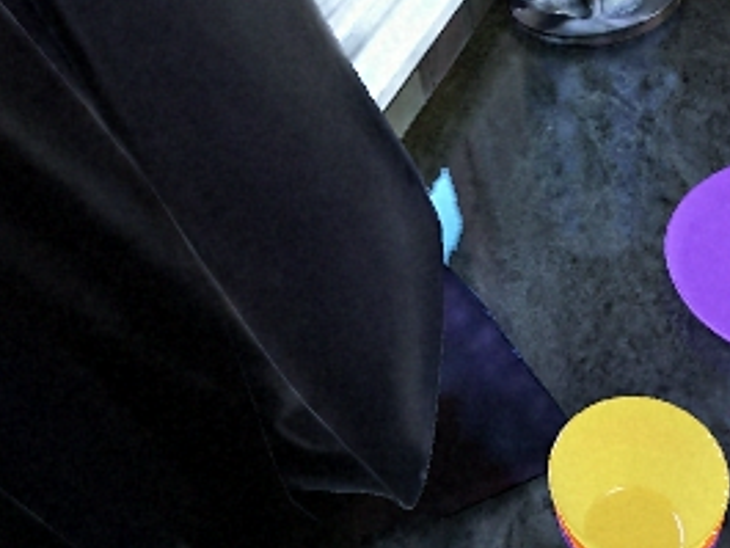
**Looking from the camera, how much further away is the spot at pixel [326, 172] than the spot at pixel [50, 130] in cm? Tell me briefly.**
Close to 8.5 cm.

**Looking from the camera, how much further away is the spot at pixel [538, 458] than the spot at pixel [64, 384] in cm? Tell me briefly.**
Close to 10.2 cm.

**I need to know which is nearer the camera, the spot at pixel [345, 235] or the spot at pixel [210, 64]. Tell me briefly.**
The spot at pixel [210, 64] is closest.

**The yellow cup at [654, 491]: less than 70 cm from camera?**
Yes.

**What distance is there between the spot at pixel [64, 384] and the yellow cup at [654, 491] in cm? Tell me briefly.**
Estimated: 29.8 cm.

